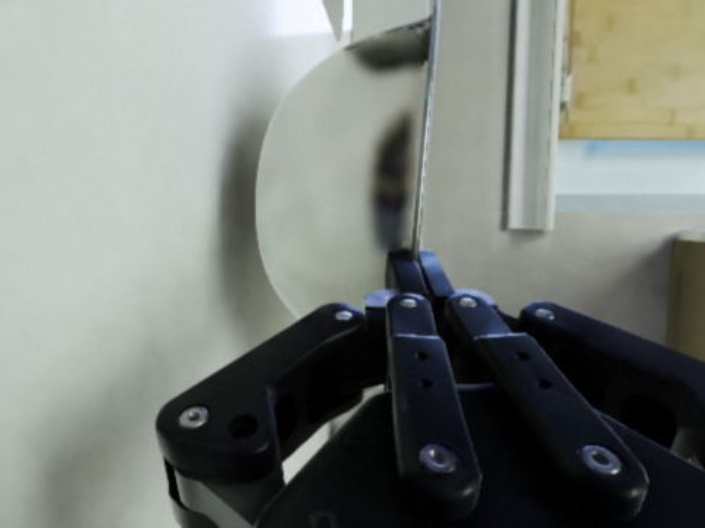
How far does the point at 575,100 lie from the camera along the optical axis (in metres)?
0.69

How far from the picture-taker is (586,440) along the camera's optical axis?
0.08 meters

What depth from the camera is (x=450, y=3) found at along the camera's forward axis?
27.12 inches

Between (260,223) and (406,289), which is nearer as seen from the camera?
(406,289)

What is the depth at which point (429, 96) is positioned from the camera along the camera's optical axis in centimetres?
15.7

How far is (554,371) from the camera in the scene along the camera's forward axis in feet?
0.31

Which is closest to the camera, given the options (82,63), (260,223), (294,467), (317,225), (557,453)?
(557,453)

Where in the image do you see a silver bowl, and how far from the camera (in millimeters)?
(316,203), 181 millimeters

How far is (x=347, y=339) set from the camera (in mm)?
116

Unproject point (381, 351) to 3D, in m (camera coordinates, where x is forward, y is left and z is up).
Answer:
(0.122, -0.007, -0.023)

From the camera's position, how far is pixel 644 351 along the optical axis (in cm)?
10.9

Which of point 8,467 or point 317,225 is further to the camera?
point 317,225

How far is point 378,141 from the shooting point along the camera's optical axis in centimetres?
17.0

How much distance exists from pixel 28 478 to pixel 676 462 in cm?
13.6

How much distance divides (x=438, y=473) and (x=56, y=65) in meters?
0.12

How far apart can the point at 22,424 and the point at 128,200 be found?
0.230 feet

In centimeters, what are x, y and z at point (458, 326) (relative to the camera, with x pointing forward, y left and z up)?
(11.9, -2.7, -1.6)

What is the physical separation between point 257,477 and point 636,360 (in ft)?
0.28
